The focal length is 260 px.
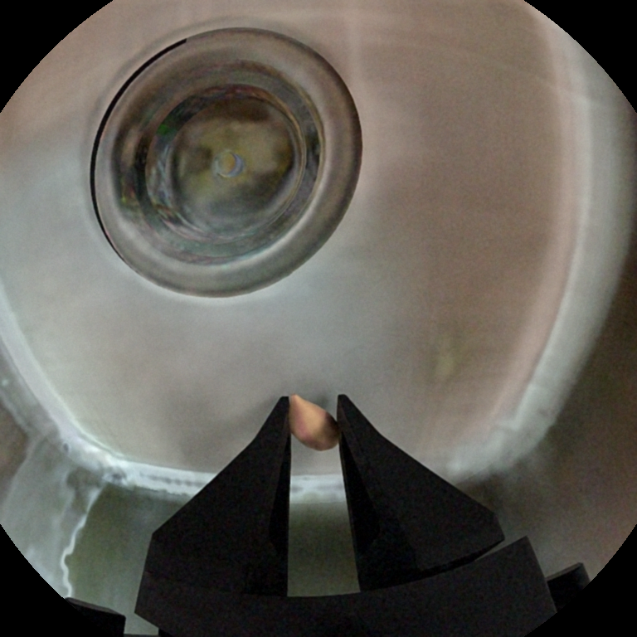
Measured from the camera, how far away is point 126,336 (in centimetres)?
9.9

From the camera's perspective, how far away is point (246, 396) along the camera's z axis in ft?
0.377

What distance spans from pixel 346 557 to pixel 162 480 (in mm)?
130

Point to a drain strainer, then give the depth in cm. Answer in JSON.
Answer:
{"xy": [249, 120], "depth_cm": 9.3}

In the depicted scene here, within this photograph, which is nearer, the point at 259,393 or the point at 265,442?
the point at 265,442

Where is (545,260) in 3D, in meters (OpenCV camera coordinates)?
(0.097, -0.025, 0.080)

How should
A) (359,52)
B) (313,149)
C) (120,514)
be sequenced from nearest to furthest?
(359,52) → (313,149) → (120,514)

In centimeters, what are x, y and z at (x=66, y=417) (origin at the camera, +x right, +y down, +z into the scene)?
(-17.6, 6.9, 11.2)

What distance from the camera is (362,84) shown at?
6.1 cm

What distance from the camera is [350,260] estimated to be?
3.64 inches

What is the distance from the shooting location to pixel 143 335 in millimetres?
100

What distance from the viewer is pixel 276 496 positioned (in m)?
0.076

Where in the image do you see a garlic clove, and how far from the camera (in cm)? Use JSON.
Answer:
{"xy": [314, 420], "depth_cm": 9.2}

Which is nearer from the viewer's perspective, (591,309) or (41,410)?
(591,309)

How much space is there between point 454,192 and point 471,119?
0.030 m

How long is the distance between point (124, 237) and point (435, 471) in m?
0.210

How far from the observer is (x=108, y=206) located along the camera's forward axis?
0.250ft

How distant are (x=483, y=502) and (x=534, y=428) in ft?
0.180

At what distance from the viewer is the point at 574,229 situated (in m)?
0.070
